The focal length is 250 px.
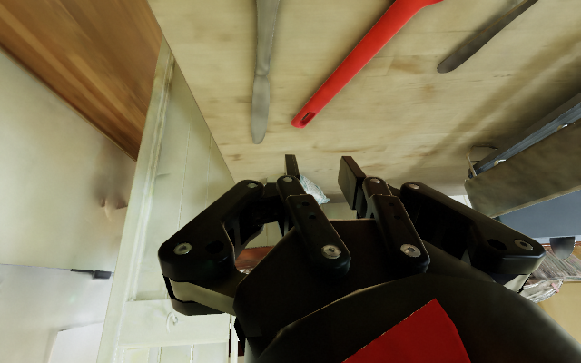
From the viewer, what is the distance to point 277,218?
0.418ft

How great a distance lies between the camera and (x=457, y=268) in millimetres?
81

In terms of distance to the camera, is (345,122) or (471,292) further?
(345,122)

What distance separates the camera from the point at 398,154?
421 mm

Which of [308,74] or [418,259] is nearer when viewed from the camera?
[418,259]

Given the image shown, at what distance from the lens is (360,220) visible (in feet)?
0.336

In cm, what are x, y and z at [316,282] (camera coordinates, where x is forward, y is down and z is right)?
(7.3, 3.0, 0.8)

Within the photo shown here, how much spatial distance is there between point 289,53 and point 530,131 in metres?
0.319

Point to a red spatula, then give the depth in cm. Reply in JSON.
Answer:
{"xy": [316, 103], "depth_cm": 27.5}

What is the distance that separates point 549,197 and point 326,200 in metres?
0.322

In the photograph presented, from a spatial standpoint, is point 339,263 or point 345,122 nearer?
point 339,263

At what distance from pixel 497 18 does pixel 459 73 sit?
0.059 meters

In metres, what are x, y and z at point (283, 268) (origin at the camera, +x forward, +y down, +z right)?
(0.077, 0.027, -0.002)

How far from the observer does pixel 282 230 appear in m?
0.126

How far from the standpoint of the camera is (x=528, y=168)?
300mm

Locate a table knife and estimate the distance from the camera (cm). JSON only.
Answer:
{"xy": [265, 24], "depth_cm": 19.3}

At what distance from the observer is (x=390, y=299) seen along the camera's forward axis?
0.140ft

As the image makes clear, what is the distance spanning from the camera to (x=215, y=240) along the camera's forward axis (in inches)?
3.31

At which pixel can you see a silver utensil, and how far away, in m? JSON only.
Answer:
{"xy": [463, 54], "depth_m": 0.232}

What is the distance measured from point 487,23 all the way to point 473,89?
3.56 inches
